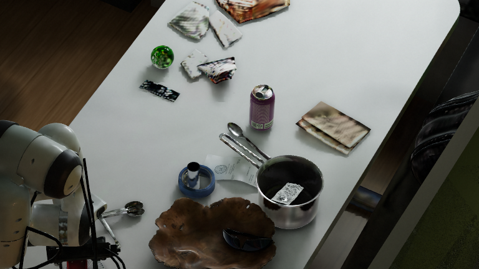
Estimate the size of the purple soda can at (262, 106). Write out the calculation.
Physical span ~ 12.8 cm
Endpoints: (261, 130), (263, 84)
Span in pixels = sqrt((263 - 261)**2 + (130 - 84)**2) = 46 px
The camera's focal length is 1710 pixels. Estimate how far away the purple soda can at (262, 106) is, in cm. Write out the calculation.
Distance = focal length * physical span / span in pixels = 1710 * 12.8 / 46 = 475.8 cm
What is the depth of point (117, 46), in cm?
580.0
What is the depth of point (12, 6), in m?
5.92
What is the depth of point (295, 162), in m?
4.35
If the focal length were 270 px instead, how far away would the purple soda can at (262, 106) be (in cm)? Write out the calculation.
Distance = focal length * physical span / span in pixels = 270 * 12.8 / 46 = 75.1 cm
